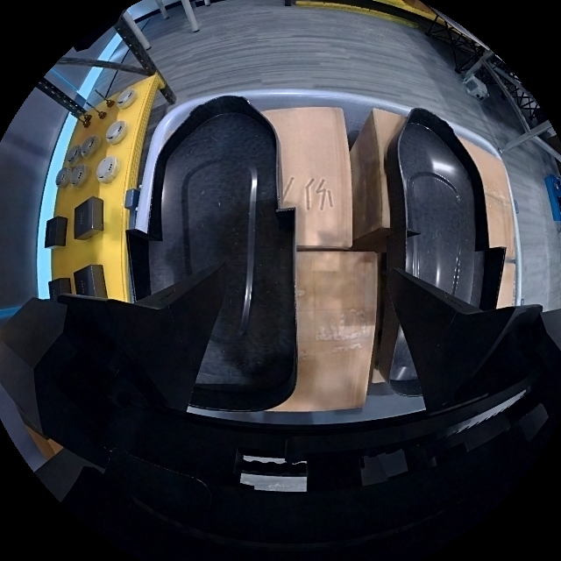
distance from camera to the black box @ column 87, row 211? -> approx. 45.4 centimeters
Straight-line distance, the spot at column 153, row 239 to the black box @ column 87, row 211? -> approx. 58.1 centimeters
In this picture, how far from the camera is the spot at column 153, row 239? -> approx. 17.9 centimeters
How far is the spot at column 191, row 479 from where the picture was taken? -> approx. 1.2 centimeters
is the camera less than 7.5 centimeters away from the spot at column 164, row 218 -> no
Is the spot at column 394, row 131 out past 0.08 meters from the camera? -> yes
